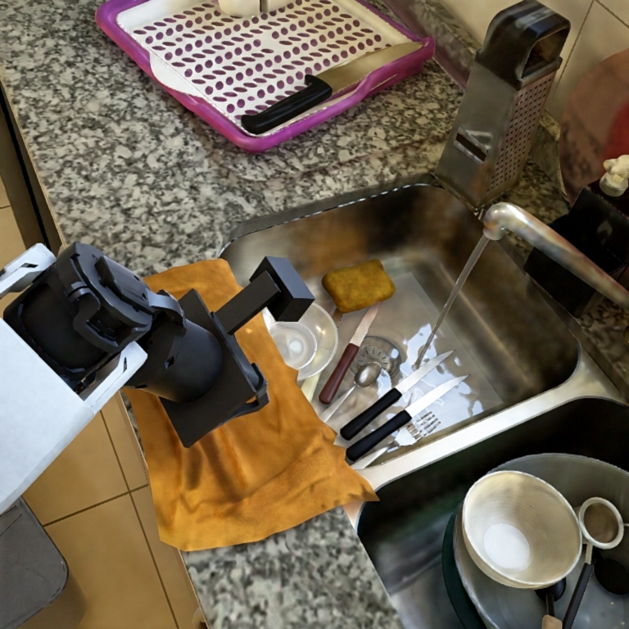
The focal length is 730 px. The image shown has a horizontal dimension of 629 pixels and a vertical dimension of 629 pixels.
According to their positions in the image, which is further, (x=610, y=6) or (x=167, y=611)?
(x=167, y=611)

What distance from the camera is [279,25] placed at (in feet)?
3.479

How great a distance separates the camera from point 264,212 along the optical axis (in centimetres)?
85.2

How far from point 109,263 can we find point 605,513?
56.3 cm

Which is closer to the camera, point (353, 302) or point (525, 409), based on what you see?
point (525, 409)

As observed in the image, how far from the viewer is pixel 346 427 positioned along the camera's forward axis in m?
0.851

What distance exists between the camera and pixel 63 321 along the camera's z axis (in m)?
0.403

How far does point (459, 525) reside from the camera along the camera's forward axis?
68.8 centimetres

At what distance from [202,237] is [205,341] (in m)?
0.334

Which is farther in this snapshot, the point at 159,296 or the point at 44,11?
the point at 44,11

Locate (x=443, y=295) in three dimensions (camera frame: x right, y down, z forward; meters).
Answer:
(0.176, -0.026, 0.992)

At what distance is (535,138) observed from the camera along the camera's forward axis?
3.058 feet

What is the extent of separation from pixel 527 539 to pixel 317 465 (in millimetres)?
224

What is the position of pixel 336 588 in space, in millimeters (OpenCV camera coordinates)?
(18, 229, 607)

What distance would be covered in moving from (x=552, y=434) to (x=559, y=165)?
0.336m

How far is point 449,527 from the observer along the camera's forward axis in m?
0.733

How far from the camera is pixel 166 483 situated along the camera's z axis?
0.644 m
